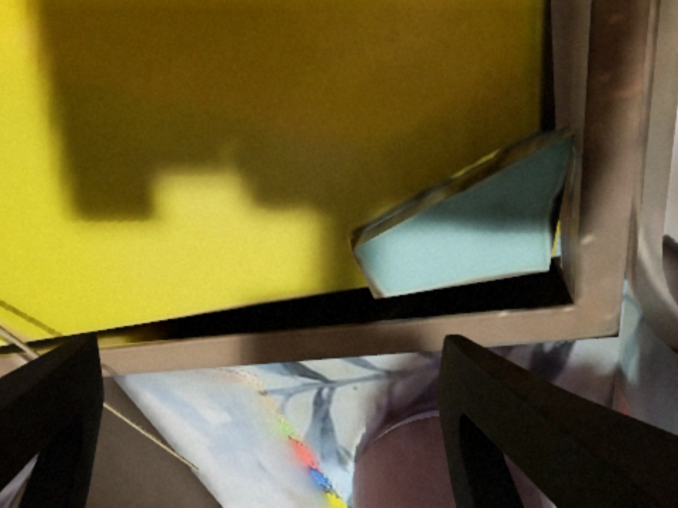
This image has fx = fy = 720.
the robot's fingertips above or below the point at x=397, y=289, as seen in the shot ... below
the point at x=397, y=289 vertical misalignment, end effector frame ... 0.5 in down
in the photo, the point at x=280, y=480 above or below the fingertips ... below
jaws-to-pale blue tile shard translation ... 1.6 in to the right, 0.2 in up, 1.7 in forward
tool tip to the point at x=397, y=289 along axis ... 1.8 in
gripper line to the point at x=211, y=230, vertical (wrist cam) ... 0.1 in up
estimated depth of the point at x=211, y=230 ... 6.7 in
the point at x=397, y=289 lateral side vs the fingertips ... right
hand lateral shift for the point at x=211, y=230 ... 0.5 in to the left
